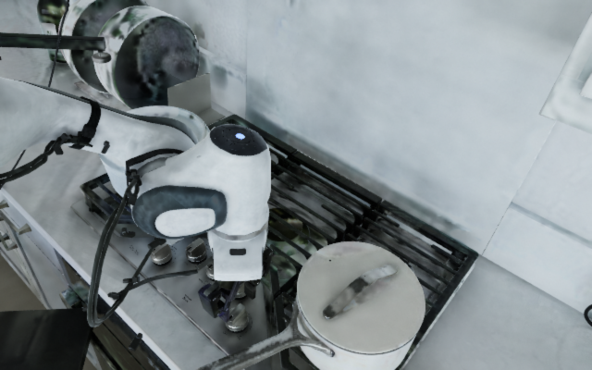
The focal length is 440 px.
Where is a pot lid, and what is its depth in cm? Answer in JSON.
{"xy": [351, 299], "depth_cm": 65.1}
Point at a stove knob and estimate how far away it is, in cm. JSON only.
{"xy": [240, 314], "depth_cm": 77.5}
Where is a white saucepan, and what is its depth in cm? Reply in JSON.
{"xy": [255, 353], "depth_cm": 60.0}
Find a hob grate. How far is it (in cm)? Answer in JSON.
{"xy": [346, 182], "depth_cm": 108.4}
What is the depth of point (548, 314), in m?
0.89
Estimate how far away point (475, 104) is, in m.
0.85
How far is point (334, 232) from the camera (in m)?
1.03
